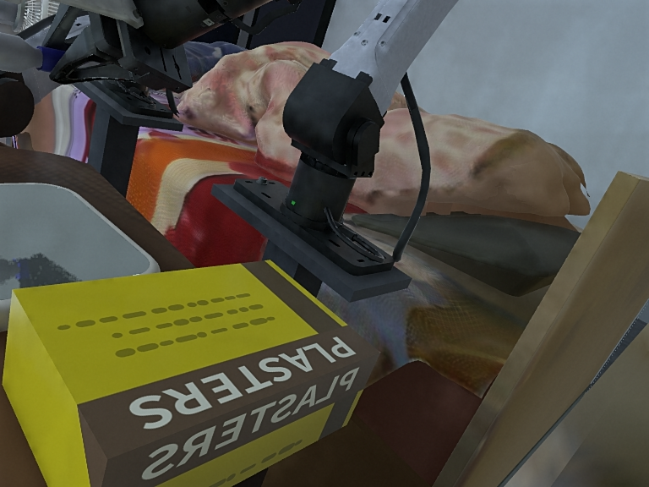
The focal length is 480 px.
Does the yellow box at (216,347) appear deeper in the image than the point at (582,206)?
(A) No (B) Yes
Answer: A
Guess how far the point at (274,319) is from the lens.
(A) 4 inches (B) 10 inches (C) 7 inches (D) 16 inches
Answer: B
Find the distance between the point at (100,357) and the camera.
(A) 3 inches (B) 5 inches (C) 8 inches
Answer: C
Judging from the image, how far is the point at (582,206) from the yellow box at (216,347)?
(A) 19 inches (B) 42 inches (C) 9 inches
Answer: B
